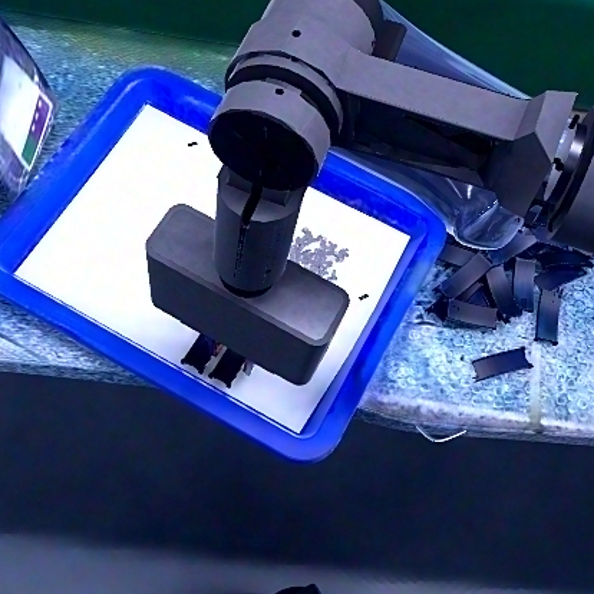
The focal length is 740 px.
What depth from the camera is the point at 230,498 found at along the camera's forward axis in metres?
1.297

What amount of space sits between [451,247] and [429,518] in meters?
0.770

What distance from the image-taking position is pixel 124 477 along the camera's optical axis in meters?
1.289

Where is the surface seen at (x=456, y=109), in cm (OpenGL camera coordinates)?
(7.3, 8.5, -34.7)

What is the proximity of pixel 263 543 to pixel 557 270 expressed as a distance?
2.555 ft

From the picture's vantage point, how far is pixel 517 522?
1.345 m

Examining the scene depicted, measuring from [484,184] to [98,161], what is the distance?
443mm

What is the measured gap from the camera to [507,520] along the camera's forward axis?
4.412ft

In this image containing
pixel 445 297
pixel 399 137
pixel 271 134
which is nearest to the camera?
pixel 271 134

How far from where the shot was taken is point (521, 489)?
54.04 inches

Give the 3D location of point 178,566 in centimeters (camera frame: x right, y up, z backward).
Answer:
(-20.4, -46.3, -123.7)

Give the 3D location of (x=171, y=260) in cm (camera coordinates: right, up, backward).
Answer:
(-8.3, 2.4, -48.3)

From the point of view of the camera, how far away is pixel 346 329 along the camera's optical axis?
66.4 centimetres

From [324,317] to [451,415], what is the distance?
0.743ft

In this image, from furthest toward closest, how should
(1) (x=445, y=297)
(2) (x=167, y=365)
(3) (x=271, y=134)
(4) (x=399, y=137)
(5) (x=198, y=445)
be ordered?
1. (5) (x=198, y=445)
2. (1) (x=445, y=297)
3. (2) (x=167, y=365)
4. (4) (x=399, y=137)
5. (3) (x=271, y=134)

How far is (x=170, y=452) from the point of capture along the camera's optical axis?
4.324 feet

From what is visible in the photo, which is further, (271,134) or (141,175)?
(141,175)

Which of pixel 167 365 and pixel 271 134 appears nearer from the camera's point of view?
pixel 271 134

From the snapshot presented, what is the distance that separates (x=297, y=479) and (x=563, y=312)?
738 millimetres

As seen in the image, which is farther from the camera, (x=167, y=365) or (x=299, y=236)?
(x=299, y=236)

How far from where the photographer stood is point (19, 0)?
799 mm

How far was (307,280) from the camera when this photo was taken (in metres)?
0.490

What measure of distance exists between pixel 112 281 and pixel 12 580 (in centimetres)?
79.0
